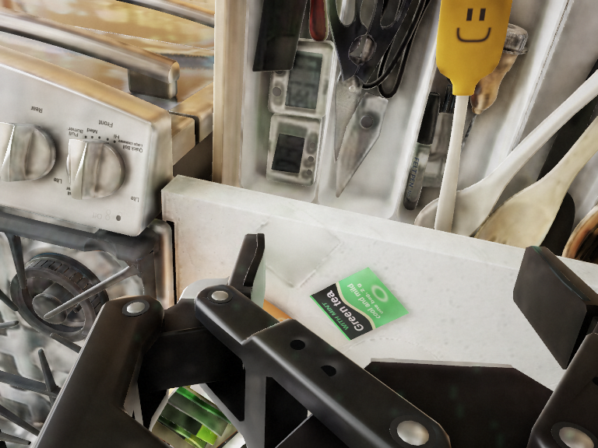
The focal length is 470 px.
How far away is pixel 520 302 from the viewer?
0.519 ft

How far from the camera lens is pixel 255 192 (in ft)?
1.553

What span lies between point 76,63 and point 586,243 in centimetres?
66.2

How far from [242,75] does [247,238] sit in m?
0.398

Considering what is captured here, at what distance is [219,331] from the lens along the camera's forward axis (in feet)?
0.346

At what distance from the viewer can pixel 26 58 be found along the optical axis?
46.1 cm

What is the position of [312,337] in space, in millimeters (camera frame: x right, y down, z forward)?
(3, 23, 95)

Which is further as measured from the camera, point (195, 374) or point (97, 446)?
point (195, 374)

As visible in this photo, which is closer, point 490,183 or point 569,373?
point 569,373

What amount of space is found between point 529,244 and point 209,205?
33.8 cm

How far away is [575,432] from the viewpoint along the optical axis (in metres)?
0.074

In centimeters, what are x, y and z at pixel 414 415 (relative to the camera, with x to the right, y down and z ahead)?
(1.9, 3.1, 7.7)

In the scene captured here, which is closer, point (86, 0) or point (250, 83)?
point (250, 83)

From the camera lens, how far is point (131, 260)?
0.449 meters

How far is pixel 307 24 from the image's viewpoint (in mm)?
497

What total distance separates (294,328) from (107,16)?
994mm

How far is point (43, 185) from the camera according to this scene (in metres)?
0.452
